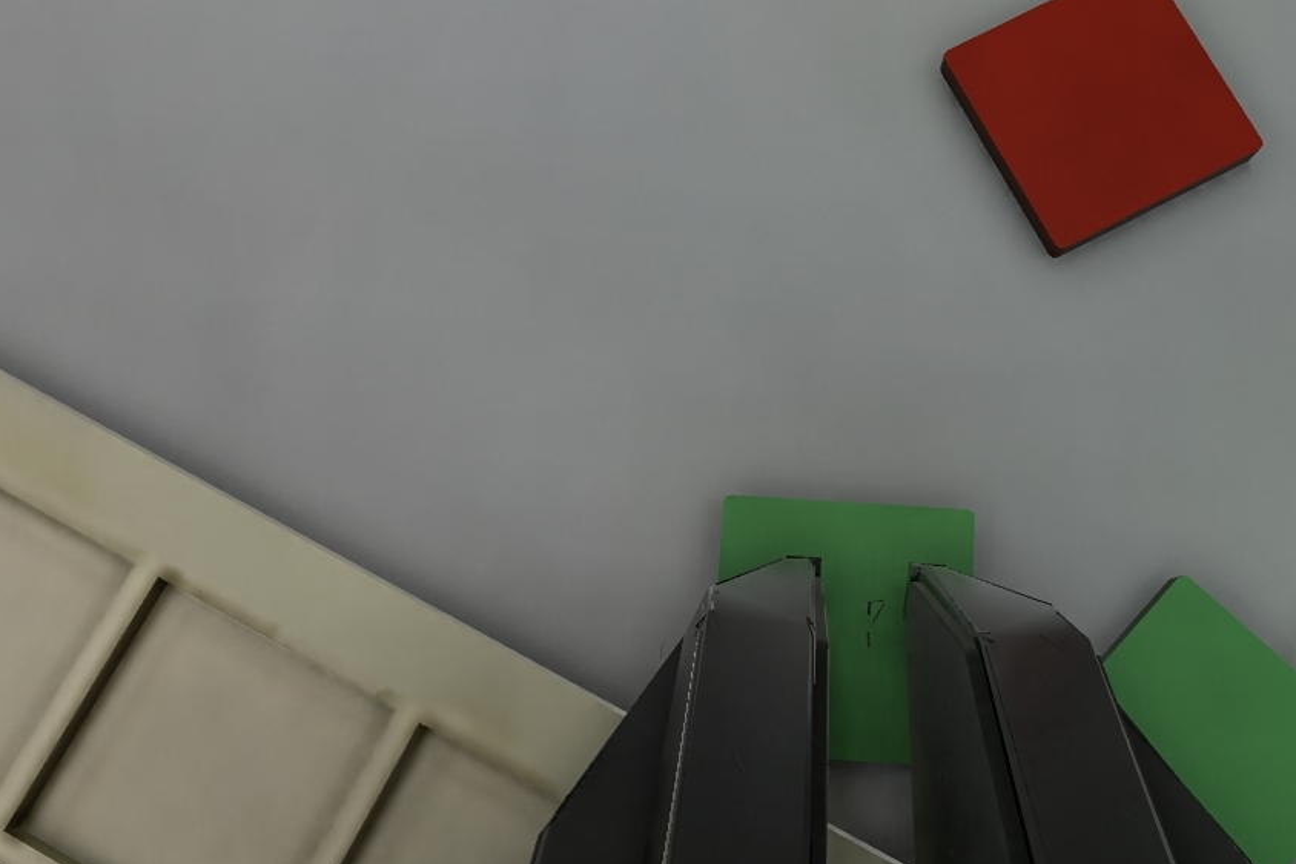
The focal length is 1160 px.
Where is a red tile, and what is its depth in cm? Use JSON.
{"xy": [1153, 109], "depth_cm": 12.0}
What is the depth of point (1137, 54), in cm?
12.1
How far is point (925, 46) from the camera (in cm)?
12.5
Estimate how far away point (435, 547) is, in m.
0.116
